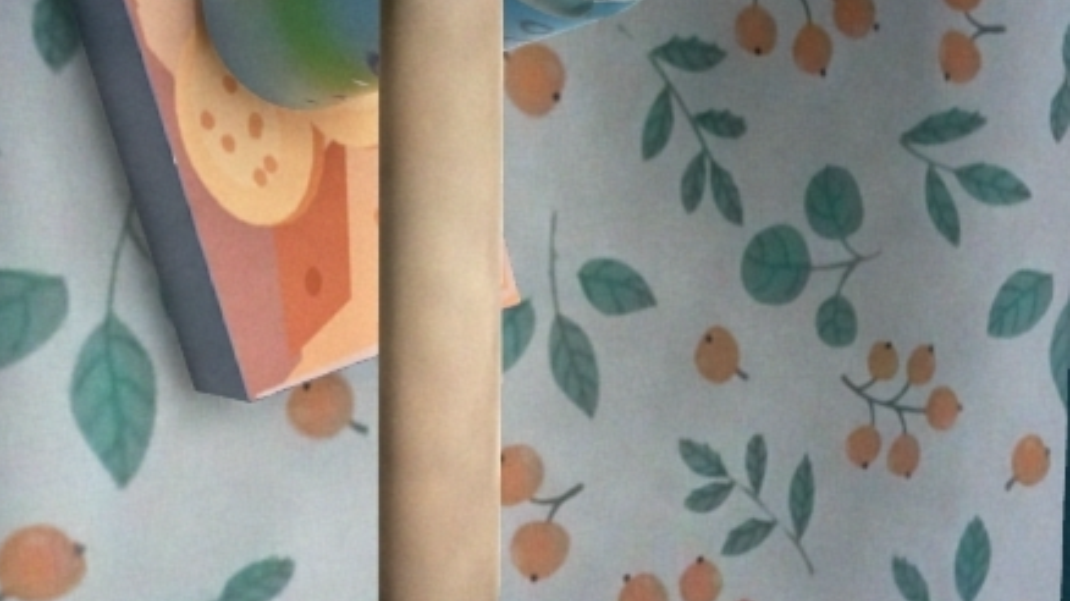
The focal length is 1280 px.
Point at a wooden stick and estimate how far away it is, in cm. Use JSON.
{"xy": [423, 372], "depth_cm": 15.7}
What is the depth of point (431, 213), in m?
0.157
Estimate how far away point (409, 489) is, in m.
0.159
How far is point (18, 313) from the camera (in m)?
0.367
